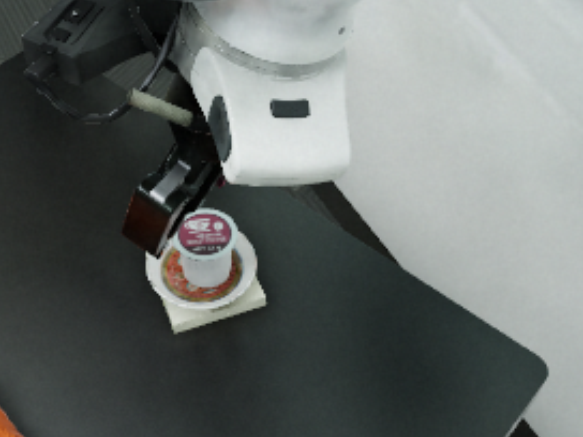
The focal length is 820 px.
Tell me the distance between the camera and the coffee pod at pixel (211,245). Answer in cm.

61.4 centimetres

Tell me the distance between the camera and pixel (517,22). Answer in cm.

103.5 centimetres

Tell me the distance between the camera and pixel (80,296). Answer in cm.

65.3 centimetres

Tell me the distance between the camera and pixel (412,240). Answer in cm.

150.4 centimetres

